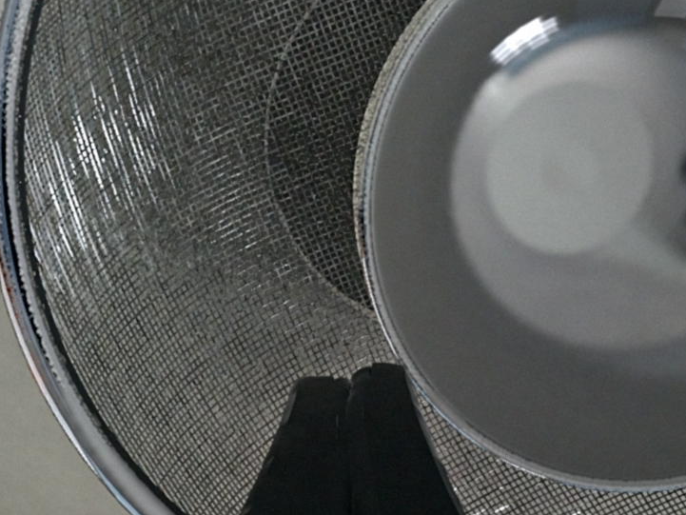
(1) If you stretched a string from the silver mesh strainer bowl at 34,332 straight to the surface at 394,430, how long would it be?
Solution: 4.0 inches.
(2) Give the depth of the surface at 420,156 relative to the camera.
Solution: 8.5 inches.
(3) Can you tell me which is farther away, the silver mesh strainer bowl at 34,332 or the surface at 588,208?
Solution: The surface at 588,208.
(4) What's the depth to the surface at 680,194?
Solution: 9.3 inches.
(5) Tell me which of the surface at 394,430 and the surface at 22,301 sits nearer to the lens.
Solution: The surface at 394,430.
